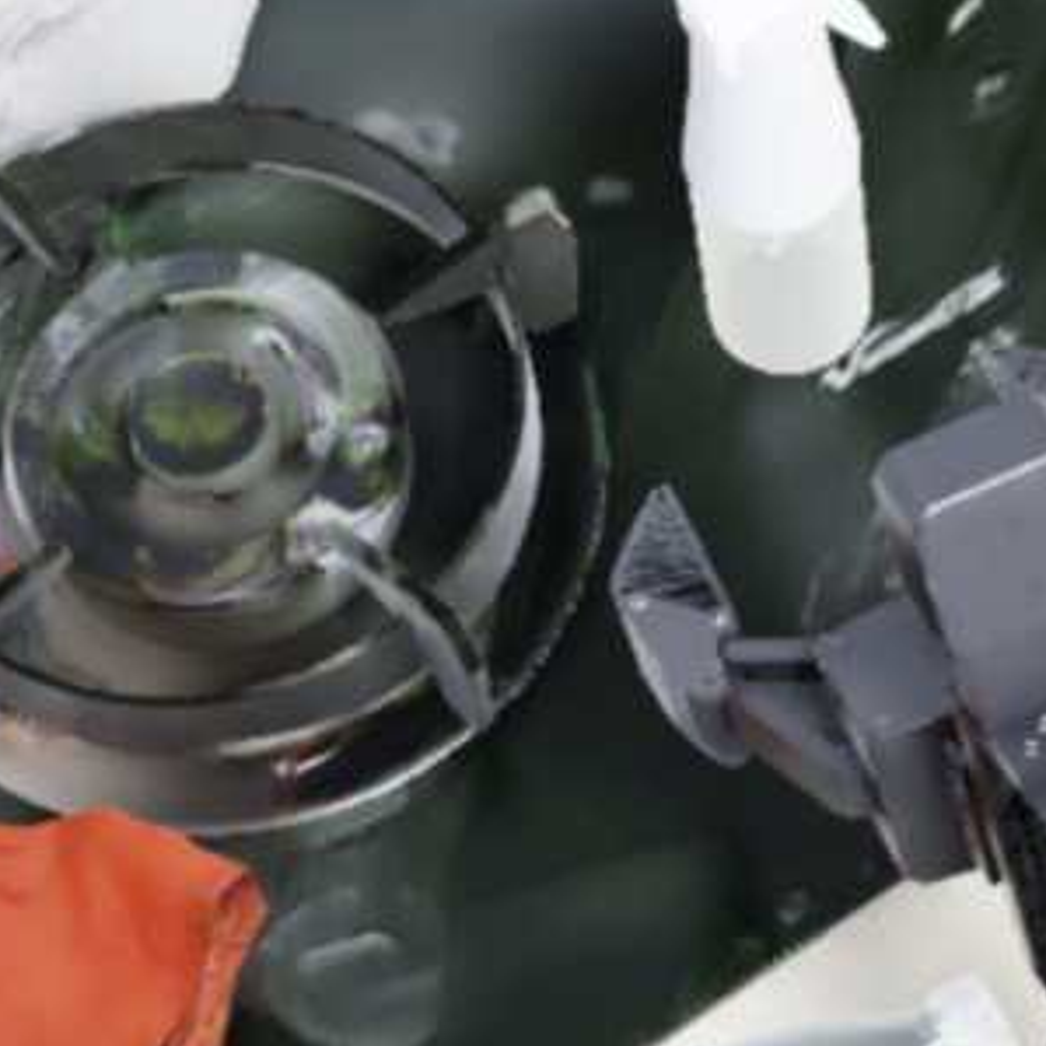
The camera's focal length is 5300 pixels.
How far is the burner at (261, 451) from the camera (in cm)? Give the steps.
Real size ≈ 12.0 cm
Edges: (3, 451), (412, 451)
Apparent size = 412 - 3 = 409 px
Depth = focal length × real size / apparent size = 5300 × 12.0 / 409 = 155.5 cm
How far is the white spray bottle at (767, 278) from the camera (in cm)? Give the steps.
Real size ≈ 4.8 cm
Edges: (707, 287), (867, 264)
Apparent size = √((867 - 707)² + (287 - 264)²) = 162 px
Depth = focal length × real size / apparent size = 5300 × 4.8 / 162 = 157.0 cm
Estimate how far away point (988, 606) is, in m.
1.23
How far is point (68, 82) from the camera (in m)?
1.63
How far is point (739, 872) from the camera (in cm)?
152.9
